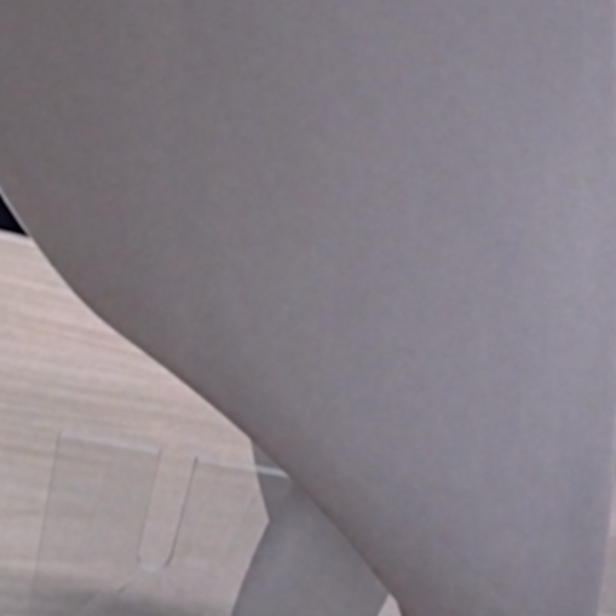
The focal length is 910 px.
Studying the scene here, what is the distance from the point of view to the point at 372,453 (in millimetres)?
76

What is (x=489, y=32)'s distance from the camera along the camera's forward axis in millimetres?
71

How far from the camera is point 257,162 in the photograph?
0.074 m

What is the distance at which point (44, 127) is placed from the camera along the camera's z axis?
0.084m

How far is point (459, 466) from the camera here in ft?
0.245

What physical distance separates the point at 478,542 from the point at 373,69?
0.040 m

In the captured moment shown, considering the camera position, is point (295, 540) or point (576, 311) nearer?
point (576, 311)

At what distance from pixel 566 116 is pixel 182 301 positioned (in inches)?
1.41

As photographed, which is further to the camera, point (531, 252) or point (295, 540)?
point (295, 540)

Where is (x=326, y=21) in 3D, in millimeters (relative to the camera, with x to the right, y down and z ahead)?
(1, -22, 71)

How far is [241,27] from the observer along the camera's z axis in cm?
7.2

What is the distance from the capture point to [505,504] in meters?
0.075

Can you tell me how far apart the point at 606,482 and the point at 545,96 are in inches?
1.37

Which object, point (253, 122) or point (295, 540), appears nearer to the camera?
point (253, 122)

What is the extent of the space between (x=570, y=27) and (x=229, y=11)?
0.088ft

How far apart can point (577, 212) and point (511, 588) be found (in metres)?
0.033

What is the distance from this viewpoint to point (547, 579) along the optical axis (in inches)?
3.08

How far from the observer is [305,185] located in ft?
0.242

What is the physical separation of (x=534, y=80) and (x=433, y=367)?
2.4 centimetres

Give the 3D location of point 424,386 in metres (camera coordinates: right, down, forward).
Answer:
(0.010, 0.007, 0.074)

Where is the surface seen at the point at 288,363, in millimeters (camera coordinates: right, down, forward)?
(-2, 5, 77)
